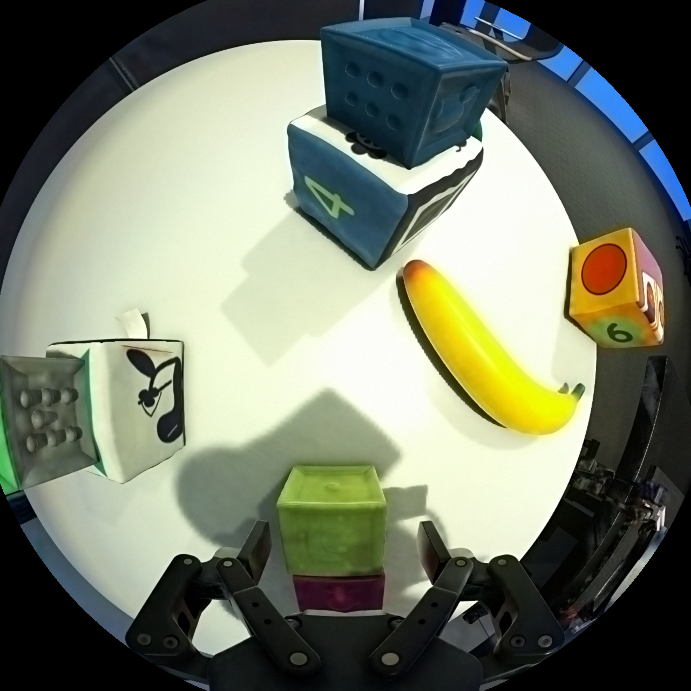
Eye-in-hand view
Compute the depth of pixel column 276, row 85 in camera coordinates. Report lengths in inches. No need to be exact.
I'd say 7 in.
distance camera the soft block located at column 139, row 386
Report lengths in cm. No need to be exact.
Estimated at 11 cm.
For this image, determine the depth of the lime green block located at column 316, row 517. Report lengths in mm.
Around 108 mm.
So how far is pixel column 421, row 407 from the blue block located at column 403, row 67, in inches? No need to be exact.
I'd say 7 in.
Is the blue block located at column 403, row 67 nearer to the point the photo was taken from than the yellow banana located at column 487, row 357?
yes
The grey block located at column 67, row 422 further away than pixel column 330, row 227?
no
